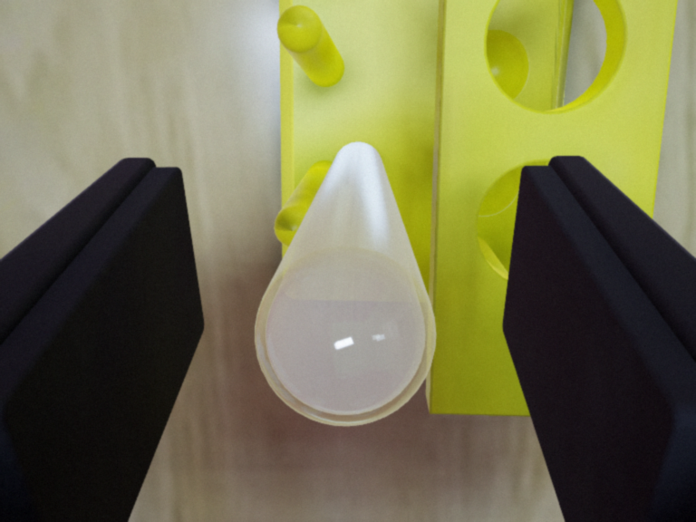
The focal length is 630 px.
[request] Looking at this photo, what's the depth of the spot at [19, 150]? In cm, please. Roughly is fine.
[reply] 20
[request] What's the depth of the spot at [601, 103] in this frame? In cm, please. Roughly is fine.
[reply] 11
[request] What's the range from the camera to the spot at [548, 88]? In cm, please. Roughly is fine.
[reply] 18
[request] How far from the camera would you say the spot at [190, 41] is? In cm, please. Roughly is fine.
[reply] 19
[request] Of the spot at [136, 304] and the spot at [272, 227], which one is farther from the camera?
[reply] spot at [272, 227]
